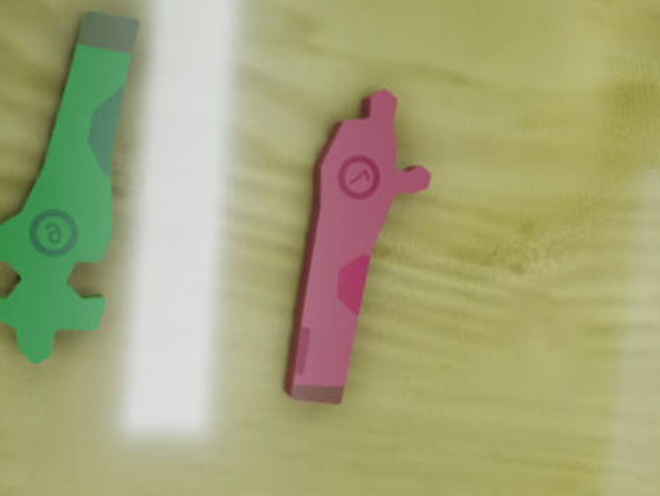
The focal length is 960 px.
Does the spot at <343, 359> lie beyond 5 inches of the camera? Yes.
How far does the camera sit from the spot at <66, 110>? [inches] Roughly 9 inches.
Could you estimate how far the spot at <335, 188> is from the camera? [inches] Roughly 9 inches.
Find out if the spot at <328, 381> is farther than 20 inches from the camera No.
